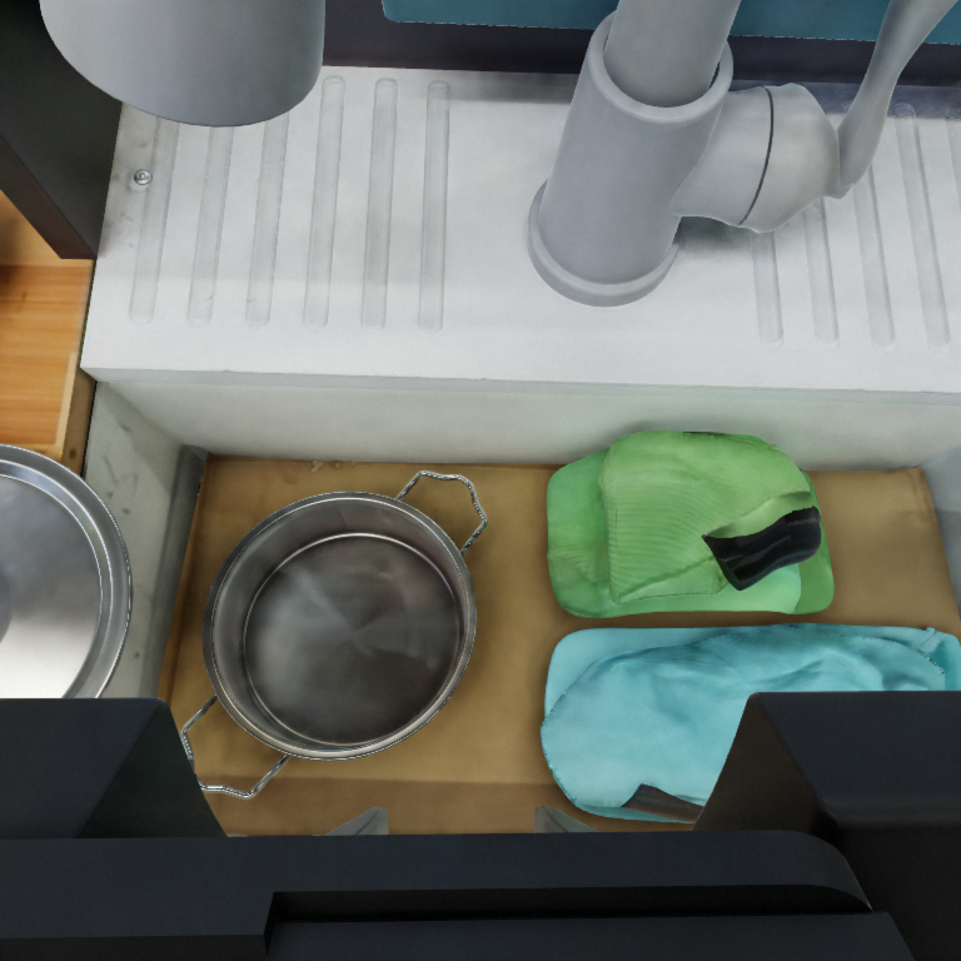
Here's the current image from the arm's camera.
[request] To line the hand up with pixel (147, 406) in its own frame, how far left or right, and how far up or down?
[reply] Left: 11.3 centimeters and up: 3.6 centimeters.
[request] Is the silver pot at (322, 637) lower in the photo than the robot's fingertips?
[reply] No.
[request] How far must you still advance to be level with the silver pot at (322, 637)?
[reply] 13.6 centimeters.
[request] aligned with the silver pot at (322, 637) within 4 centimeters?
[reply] No.
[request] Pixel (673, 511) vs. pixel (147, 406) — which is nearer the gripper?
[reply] Pixel (673, 511).
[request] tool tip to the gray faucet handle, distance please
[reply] 17.7 centimeters.
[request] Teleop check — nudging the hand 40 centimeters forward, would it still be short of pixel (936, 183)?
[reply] No.
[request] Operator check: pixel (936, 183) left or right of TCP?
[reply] Right.
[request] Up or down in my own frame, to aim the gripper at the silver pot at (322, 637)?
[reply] Down.
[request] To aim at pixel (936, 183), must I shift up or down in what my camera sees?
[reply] Up.
